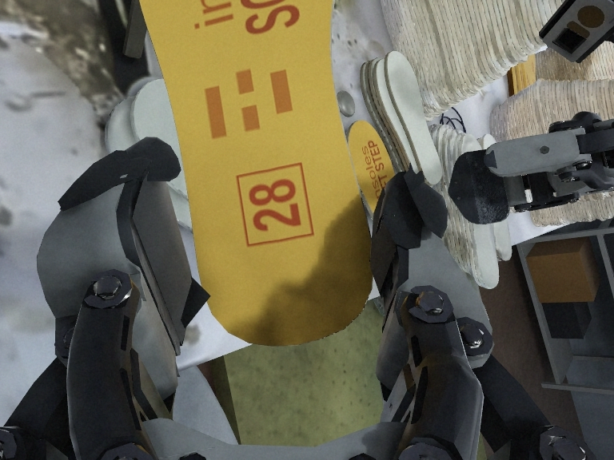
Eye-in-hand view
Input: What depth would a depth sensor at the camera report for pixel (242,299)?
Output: 13.5 centimetres.
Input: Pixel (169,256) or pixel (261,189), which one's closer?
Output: Pixel (169,256).
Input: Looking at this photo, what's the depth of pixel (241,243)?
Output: 13.6 centimetres.
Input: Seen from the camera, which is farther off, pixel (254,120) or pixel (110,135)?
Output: Pixel (110,135).
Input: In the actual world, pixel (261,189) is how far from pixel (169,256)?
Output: 4.1 centimetres.
